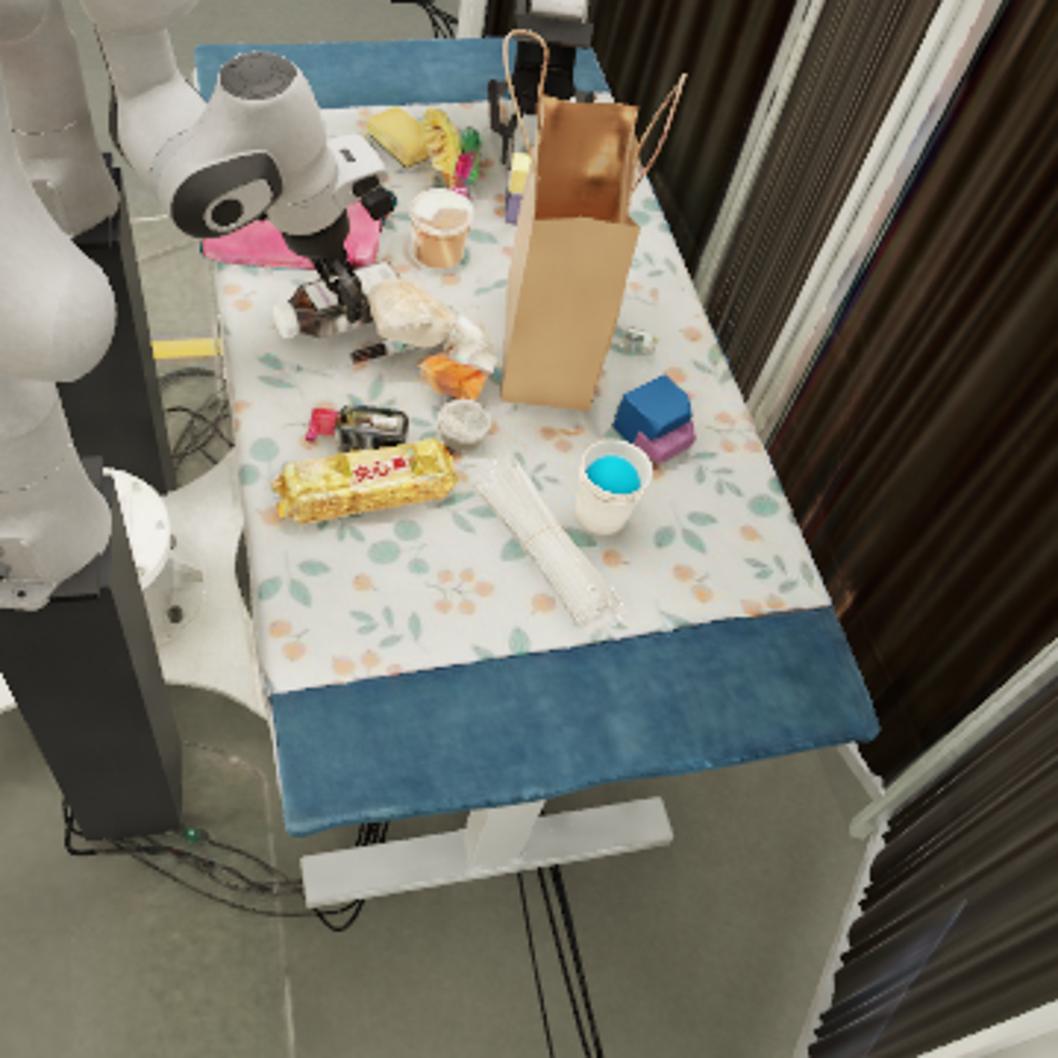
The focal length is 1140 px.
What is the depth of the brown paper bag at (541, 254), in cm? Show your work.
Physical size ≈ 33.3 cm
Edges: (501, 402), (583, 103)
Apparent size = √((583 - 501)² + (402 - 103)²) = 310 px
Depth = focal length · physical size / apparent size = 1140 · 33.3 / 310 = 122.5 cm
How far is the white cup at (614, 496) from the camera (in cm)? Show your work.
Physical size ≈ 9.6 cm
Edges: (614, 440), (614, 531)
Apparent size = 531 - 440 = 91 px
Depth = focal length · physical size / apparent size = 1140 · 9.6 / 91 = 120.3 cm
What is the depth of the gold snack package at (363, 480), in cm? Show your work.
Physical size ≈ 19.2 cm
Edges: (273, 498), (452, 464)
Apparent size = √((452 - 273)² + (498 - 464)²) = 182 px
Depth = focal length · physical size / apparent size = 1140 · 19.2 / 182 = 120.3 cm
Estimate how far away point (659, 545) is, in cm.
122.2
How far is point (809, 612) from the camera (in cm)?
119.2
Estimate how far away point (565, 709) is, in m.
1.103
